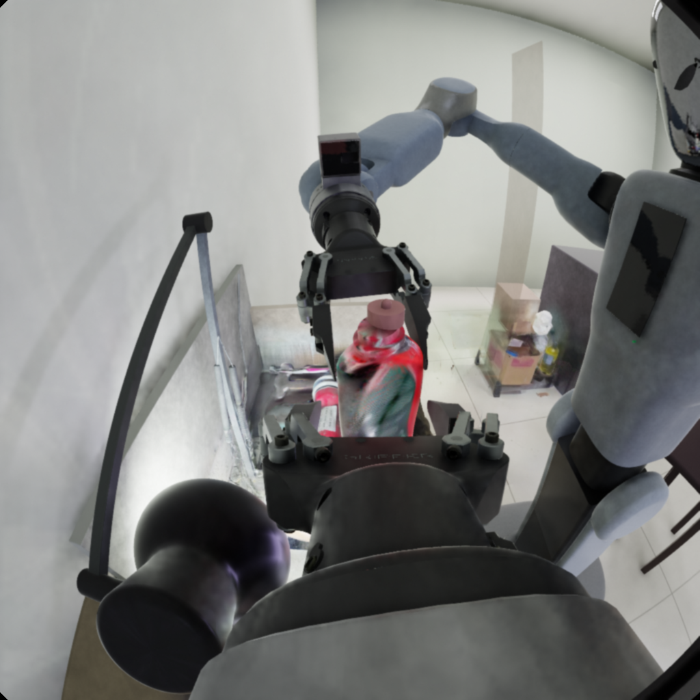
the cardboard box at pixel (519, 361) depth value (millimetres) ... 1646
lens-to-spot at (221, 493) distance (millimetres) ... 210
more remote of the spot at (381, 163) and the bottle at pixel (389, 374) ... spot at (381, 163)
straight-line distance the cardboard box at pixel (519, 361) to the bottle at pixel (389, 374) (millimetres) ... 1690
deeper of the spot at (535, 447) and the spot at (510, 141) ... spot at (535, 447)
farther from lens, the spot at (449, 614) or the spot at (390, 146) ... spot at (390, 146)
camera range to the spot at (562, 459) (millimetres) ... 503
